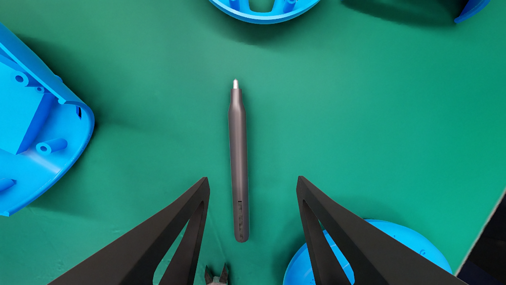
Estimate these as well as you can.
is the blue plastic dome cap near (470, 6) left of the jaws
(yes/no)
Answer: No.
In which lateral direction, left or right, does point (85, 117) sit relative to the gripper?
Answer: Left.
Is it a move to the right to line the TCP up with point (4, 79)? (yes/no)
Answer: No.
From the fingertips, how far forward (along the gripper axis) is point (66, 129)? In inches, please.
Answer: 1.8in.
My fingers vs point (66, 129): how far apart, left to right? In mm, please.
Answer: 158mm left.
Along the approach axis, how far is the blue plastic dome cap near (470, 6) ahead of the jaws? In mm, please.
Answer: 75mm.
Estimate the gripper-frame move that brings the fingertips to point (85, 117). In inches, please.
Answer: 5.2in left, then 1.2in up, then 1.7in forward.
